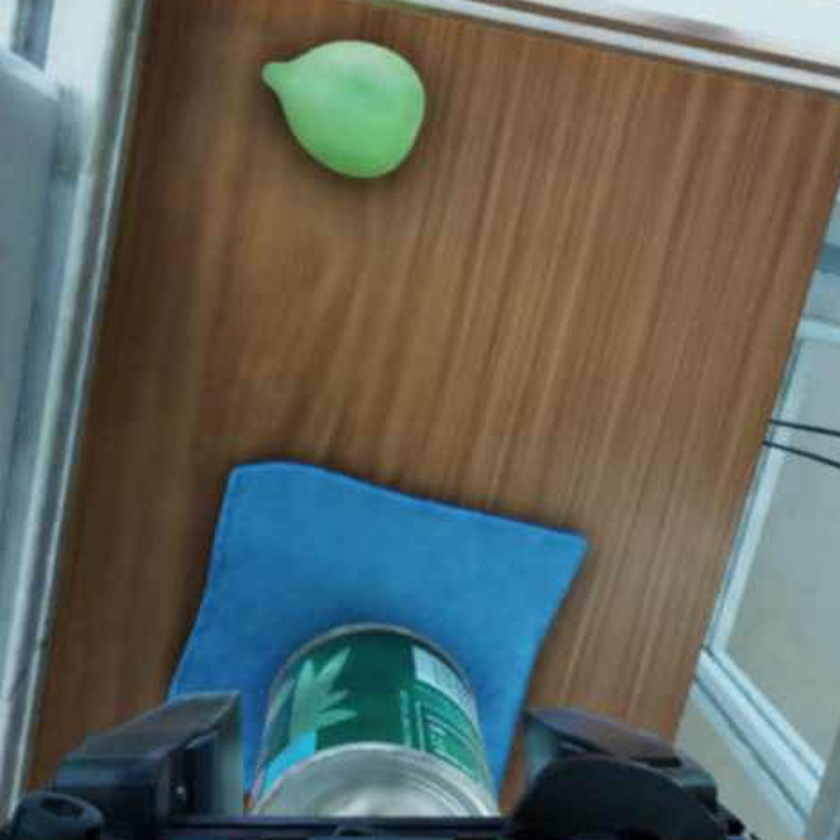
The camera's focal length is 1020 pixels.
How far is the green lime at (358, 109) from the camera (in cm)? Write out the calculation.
Actual size ~ 3.6 cm
Opposite edges: (322, 44), (391, 169)
Size in pixels = sqrt((391 - 322)**2 + (169 - 44)**2) = 143 px
Distance = focal length * actual size / size in pixels = 1020 * 3.6 / 143 = 25.7 cm
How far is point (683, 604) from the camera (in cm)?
32.1
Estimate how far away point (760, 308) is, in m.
0.302
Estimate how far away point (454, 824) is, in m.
0.139
